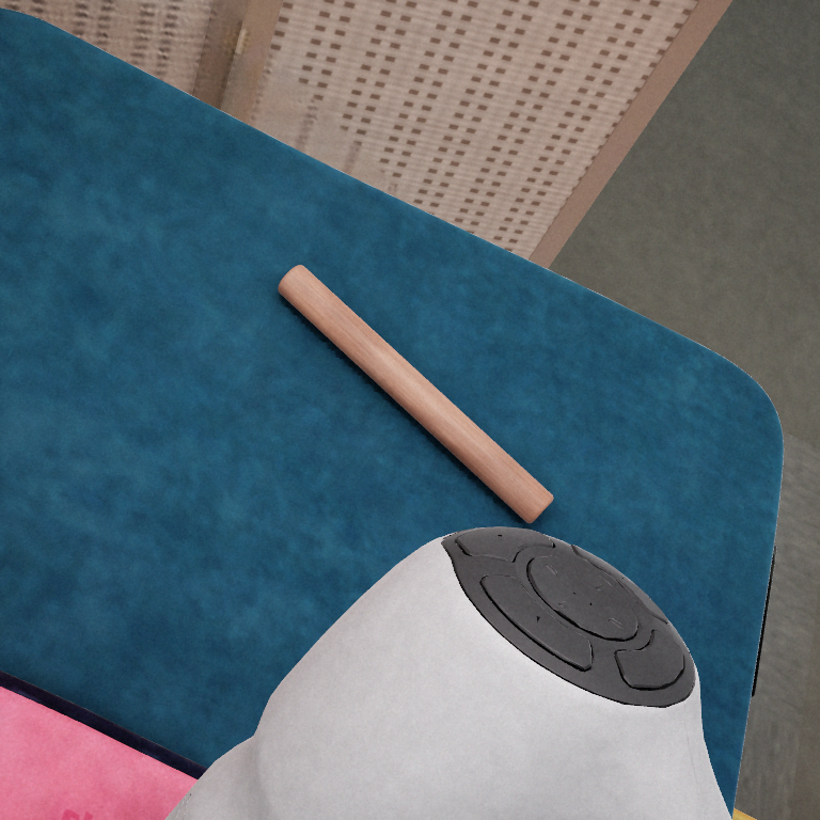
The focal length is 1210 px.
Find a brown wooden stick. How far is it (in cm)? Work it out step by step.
Location: (349, 324)
Endpoints: (285, 274), (542, 511)
Size in pixels = √((542 - 285)² + (511 - 274)²) = 350 px
True size ≈ 23.4 cm
Distance from the camera = focal length × true size / size in pixels = 1210 × 23.4 / 350 = 80.9 cm
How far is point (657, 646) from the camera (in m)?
0.300
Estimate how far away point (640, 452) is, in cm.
87.3
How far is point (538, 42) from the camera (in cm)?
131.8
